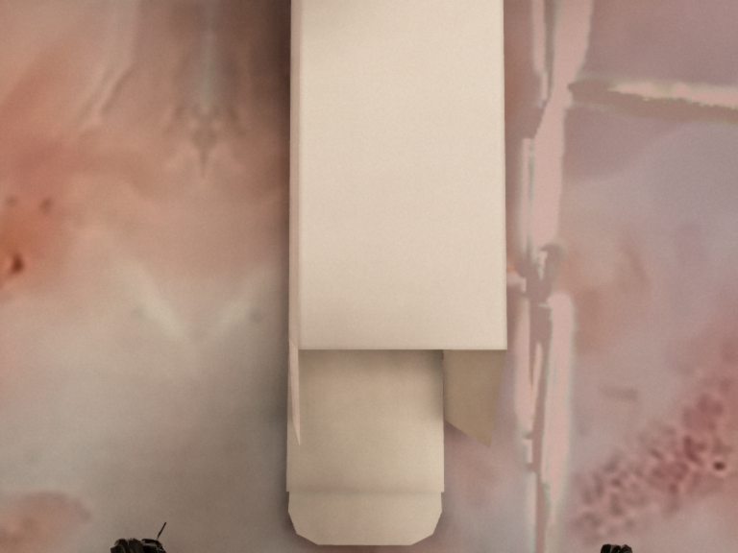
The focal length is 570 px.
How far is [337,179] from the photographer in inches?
4.37

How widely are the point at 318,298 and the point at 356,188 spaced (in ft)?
0.07

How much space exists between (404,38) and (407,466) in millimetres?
101

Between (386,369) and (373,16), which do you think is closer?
(373,16)

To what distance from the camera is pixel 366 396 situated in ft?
0.48

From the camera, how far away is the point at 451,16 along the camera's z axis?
0.369 ft

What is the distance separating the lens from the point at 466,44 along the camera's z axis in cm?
11.2

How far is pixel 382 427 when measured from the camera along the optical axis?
0.480ft

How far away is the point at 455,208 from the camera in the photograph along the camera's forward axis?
11.1 centimetres

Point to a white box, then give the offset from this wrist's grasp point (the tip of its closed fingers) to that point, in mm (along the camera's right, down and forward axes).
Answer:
(360, 437), offset (-4, -6, 56)

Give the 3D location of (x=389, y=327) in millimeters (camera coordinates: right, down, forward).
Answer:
(4, 10, 110)

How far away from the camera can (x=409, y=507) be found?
142 mm

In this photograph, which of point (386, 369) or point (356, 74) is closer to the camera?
point (356, 74)

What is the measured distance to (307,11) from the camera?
11.3cm

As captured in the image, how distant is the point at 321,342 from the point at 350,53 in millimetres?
57

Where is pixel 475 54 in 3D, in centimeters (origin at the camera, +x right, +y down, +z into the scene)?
(2.1, -4.4, 11.2)
